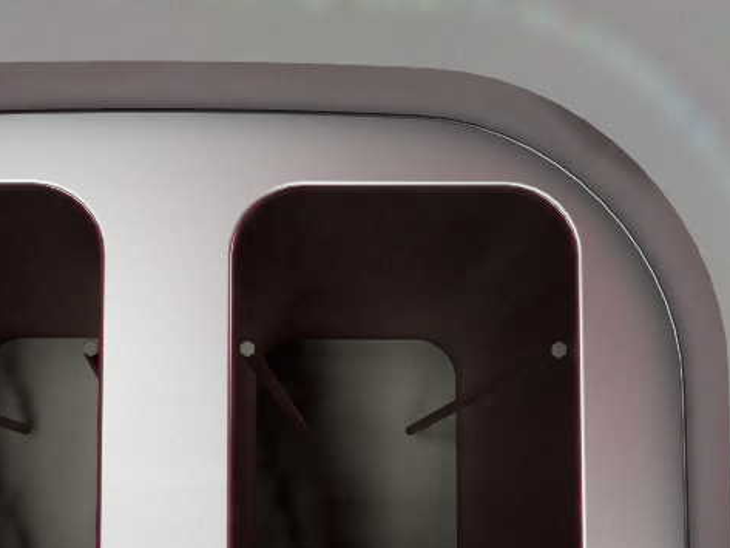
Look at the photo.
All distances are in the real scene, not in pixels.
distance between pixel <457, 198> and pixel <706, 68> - 1.1 in
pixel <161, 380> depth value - 5.6 in
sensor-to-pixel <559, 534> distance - 6.0 in
